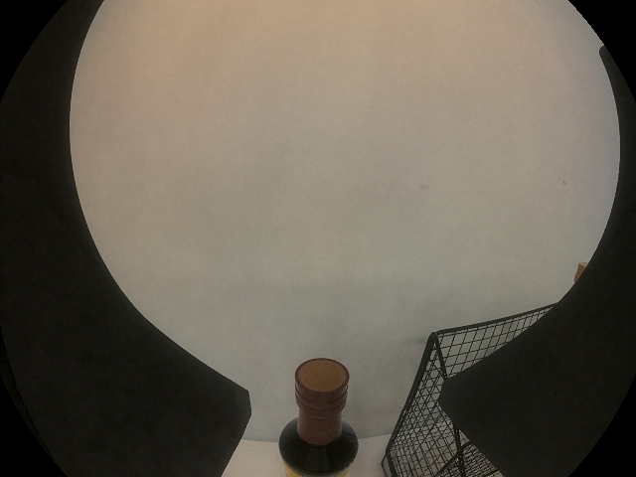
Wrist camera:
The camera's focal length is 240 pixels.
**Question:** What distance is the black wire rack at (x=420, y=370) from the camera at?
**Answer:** Approximately 172 mm.

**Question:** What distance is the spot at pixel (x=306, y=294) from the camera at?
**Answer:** Approximately 209 mm.

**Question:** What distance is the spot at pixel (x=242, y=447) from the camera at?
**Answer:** Approximately 238 mm.

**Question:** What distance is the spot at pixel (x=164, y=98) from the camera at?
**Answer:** Approximately 164 mm.

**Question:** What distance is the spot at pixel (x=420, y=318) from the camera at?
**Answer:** Approximately 224 mm.

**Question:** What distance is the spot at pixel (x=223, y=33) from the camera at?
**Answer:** Approximately 154 mm.

